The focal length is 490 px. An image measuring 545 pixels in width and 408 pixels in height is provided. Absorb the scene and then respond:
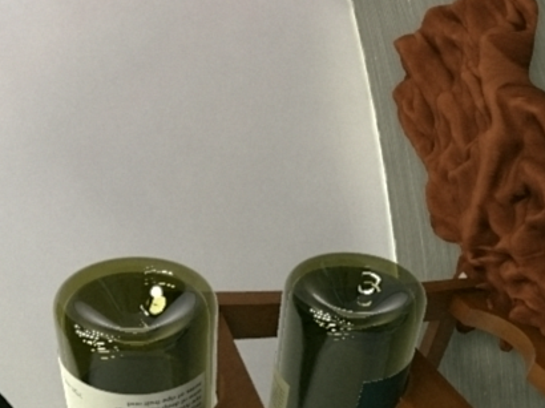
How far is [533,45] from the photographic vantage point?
33.1 cm

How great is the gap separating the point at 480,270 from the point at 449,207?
0.071m

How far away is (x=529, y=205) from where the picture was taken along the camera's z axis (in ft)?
1.031

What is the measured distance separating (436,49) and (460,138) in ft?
0.297

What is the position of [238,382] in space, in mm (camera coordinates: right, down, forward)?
(-15, 89, 233)

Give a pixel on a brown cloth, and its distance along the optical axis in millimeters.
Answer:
(504, 160), 323 millimeters

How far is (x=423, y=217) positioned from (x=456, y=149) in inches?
3.43

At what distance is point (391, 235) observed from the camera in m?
0.533

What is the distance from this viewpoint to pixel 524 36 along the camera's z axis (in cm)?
32.6

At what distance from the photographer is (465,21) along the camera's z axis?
0.359 meters

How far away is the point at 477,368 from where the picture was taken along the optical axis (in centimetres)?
37.7

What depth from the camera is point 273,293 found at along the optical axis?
0.314 meters

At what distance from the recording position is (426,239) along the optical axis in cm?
45.7

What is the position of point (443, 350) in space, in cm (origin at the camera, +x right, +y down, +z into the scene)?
(14.5, 12.5, 38.5)

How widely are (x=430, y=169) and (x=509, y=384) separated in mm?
203
